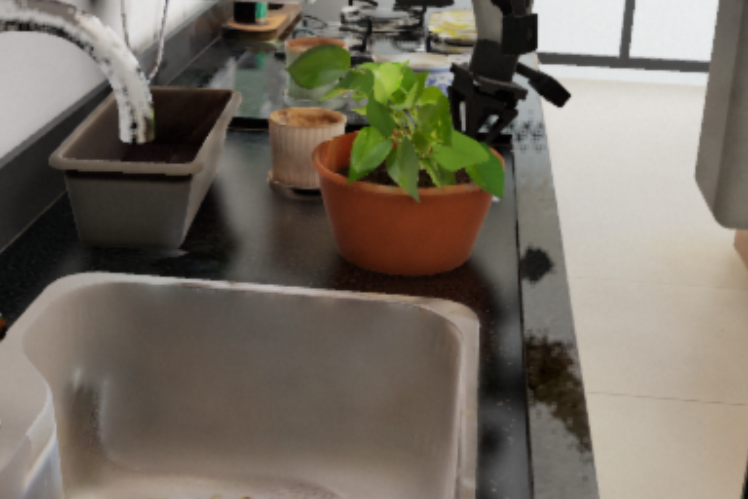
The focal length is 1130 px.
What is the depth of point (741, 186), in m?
1.261
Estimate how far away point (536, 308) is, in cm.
110.2
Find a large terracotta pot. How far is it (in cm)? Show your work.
Location: (413, 193)
Edge pixels: (378, 62), (440, 272)
Span in the image = sqrt((440 - 378)**2 + (272 - 62)**2) = 219 px
True span ~ 23.6 cm
Depth = focal length * true span / span in the image = 1130 * 23.6 / 219 = 121.8 cm
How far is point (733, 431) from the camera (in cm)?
264.8
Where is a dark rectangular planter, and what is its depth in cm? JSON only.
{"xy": [174, 184], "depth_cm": 122.5}
